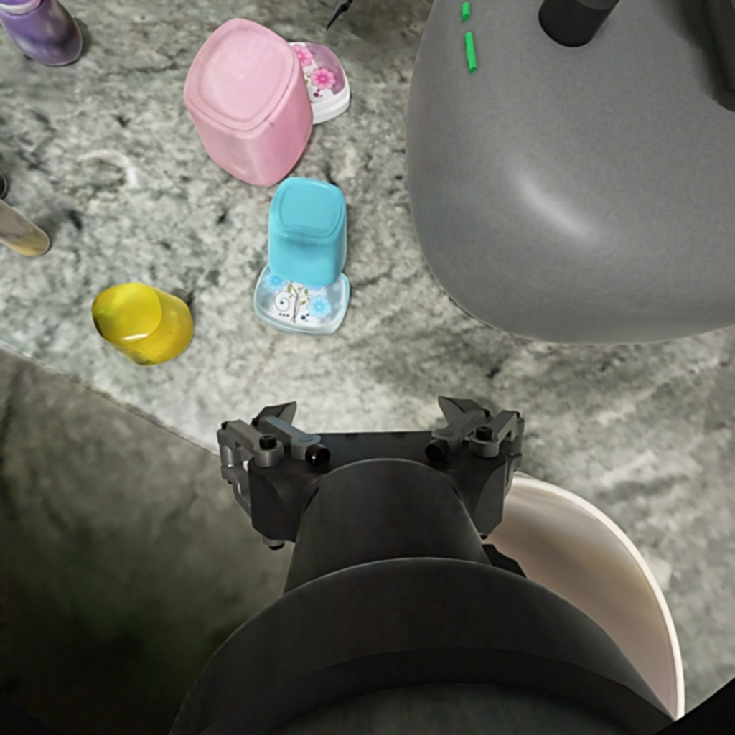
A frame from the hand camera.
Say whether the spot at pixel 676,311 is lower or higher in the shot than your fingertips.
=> higher
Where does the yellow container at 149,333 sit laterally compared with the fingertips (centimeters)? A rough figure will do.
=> 26 centimeters to the left
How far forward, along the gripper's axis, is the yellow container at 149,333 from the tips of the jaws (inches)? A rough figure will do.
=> about 7 inches
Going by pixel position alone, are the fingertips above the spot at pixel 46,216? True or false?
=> false
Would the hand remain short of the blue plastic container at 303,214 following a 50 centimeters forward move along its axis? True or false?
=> false
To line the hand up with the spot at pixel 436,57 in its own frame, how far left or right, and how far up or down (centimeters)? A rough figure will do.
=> 9 centimeters to the right, 34 centimeters up
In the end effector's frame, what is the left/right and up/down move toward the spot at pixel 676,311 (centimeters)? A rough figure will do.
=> 33 centimeters to the right, 6 centimeters up
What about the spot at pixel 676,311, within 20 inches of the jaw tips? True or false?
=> true
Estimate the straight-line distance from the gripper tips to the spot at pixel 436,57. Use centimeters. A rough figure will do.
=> about 40 centimeters
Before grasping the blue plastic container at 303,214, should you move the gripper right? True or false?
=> false
